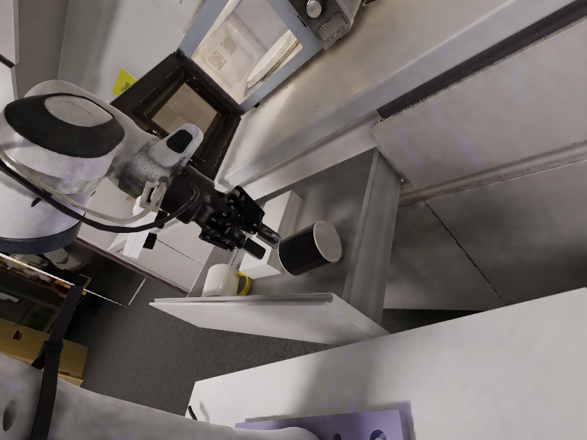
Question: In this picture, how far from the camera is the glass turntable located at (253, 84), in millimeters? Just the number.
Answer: 789

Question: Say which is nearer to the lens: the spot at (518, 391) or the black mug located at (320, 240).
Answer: spot at (518, 391)

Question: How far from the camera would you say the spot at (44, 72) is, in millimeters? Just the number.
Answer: 1272

